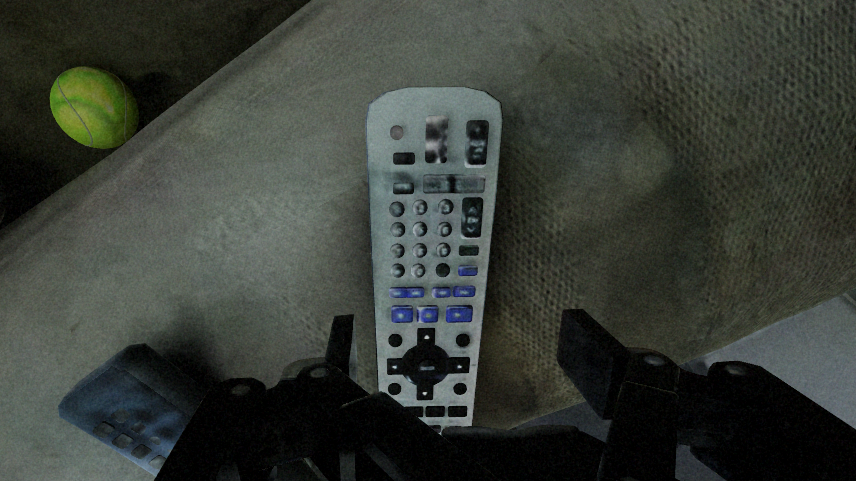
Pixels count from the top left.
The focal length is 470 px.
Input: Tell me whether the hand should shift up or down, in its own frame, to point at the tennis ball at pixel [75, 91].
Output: You'd move up.
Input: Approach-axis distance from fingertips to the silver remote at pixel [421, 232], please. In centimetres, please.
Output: Close to 2.3 cm.
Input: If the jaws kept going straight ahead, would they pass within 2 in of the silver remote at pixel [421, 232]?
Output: Yes.
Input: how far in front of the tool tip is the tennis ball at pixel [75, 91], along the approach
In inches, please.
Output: Roughly 9.8 in ahead of the tips.
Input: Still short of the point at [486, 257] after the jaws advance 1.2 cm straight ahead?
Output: Yes.
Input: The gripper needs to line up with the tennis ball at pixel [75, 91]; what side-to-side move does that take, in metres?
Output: That's 0.255 m left.
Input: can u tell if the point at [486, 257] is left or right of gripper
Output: Pretty sure it's right.
